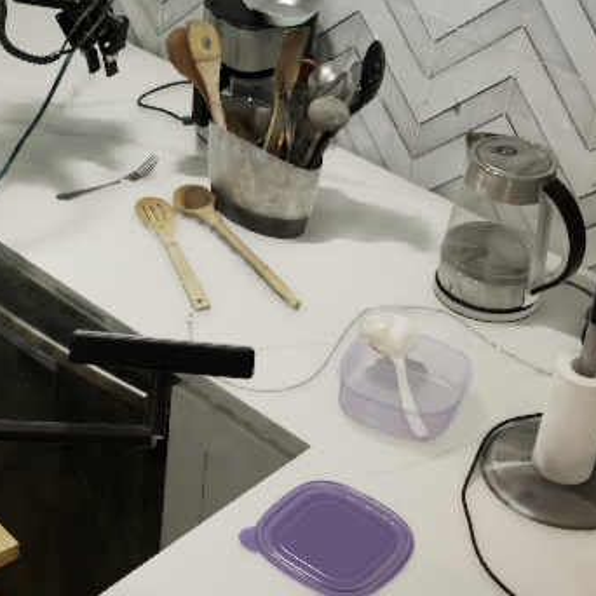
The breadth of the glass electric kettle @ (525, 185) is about 0.2 m.
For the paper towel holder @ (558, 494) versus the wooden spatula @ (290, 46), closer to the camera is the paper towel holder.
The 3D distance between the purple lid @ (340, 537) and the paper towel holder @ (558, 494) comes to 0.3 m.
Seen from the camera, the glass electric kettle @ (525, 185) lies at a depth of 2.0 m.
